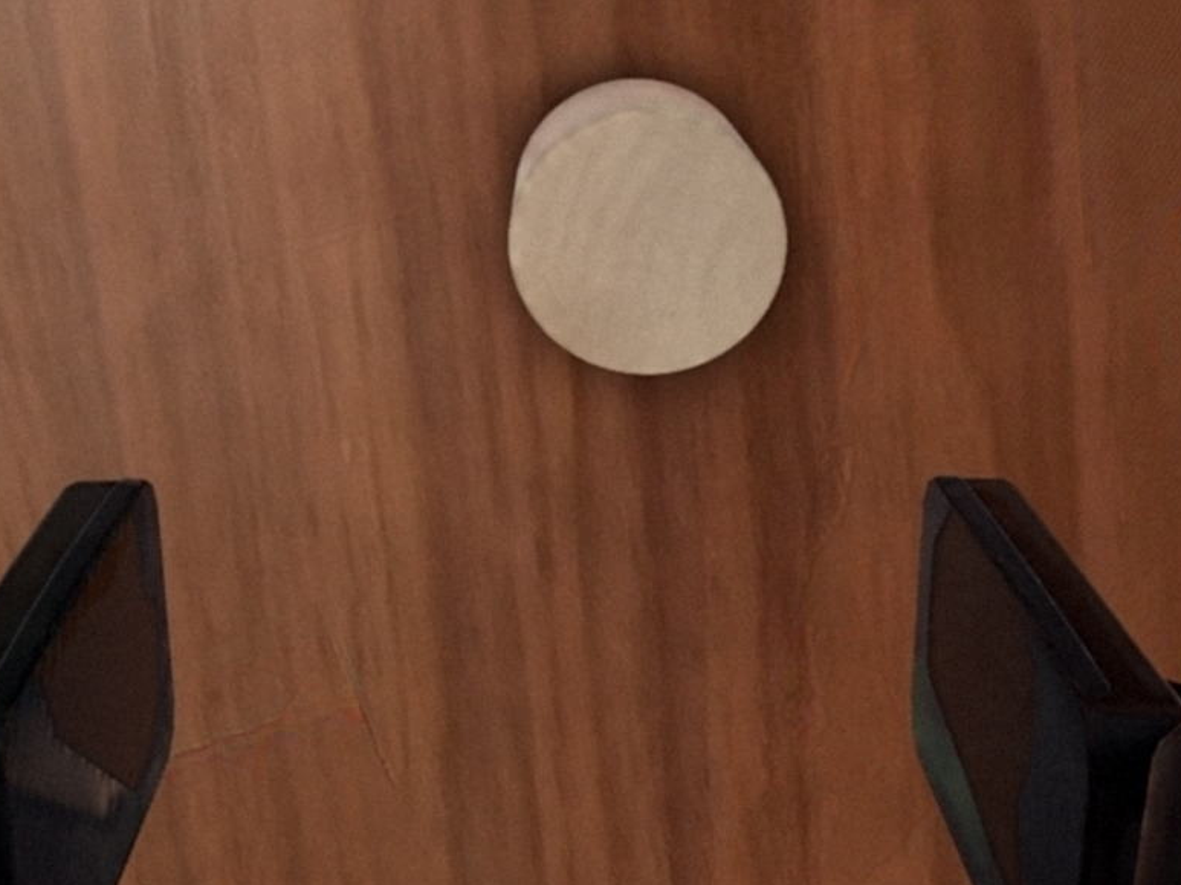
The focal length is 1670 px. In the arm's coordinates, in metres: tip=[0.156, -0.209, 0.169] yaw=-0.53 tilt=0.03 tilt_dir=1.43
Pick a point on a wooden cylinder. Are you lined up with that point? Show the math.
Wooden cylinder: pixel (650, 251)
Where the gripper would land: (548, 317)
Offset right in the picture ≈ 0.011 m
Offset up in the picture ≈ 0.015 m
Picture right, in the arm's axes = (cos(yaw), sin(yaw)) = (cos(-0.53), sin(-0.53)) = (0.863, -0.506)
Picture up, in the arm's axes = (-sin(yaw), cos(yaw)) = (0.506, 0.863)
Move = offset right × picture right + offset up × picture up = 0.011 × (0.863, -0.506) + 0.015 × (0.506, 0.863) = (0.017, 0.007) m
Target = tip + move = (0.156, -0.209) + (0.017, 0.007) = (0.173, -0.202) m
Length of the move = √(0.017² + 0.007²) = 0.018 m
Lined up (within 0.02 m)? 0.018 < 0.02, so yes
